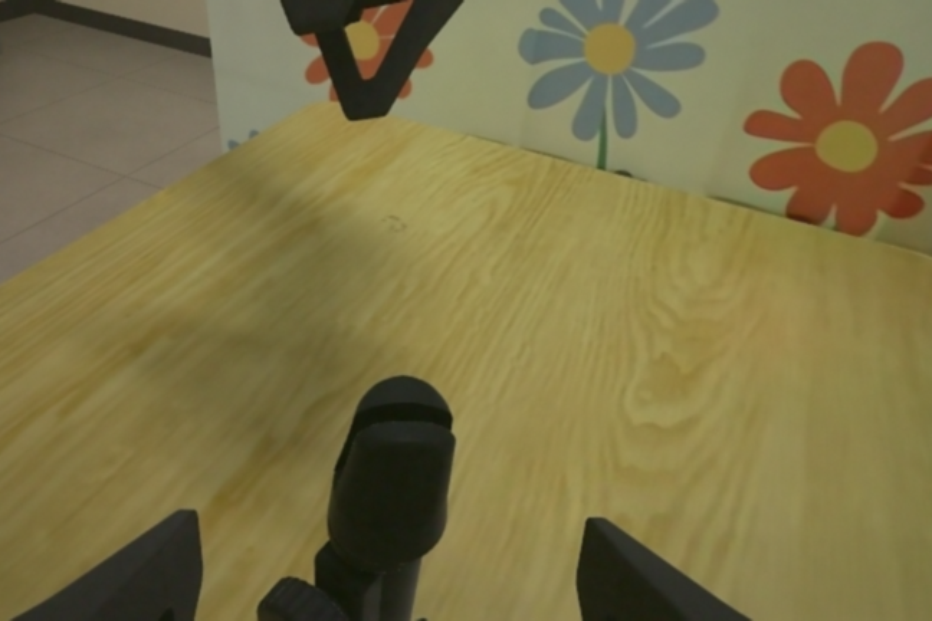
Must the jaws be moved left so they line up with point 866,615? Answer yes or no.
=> no
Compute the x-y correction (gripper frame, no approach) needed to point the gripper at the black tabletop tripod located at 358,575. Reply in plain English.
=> It's 0.7 cm left and 2.2 cm down in the gripper's frame.
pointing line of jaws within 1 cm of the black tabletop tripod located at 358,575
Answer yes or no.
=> no
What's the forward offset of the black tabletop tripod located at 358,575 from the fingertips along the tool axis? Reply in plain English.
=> The black tabletop tripod located at 358,575: 1.6 cm.
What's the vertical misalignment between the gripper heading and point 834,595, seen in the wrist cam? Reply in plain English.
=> Around 16.8 cm down, I think.
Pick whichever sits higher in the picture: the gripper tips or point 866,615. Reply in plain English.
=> In the picture, the gripper tips appear higher than point 866,615.
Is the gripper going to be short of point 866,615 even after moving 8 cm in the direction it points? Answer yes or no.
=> yes
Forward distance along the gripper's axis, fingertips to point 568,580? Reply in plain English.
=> Point 568,580 is 15.1 cm ahead.
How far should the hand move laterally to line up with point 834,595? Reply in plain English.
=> 20.3 cm right.
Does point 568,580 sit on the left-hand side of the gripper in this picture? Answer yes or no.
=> no
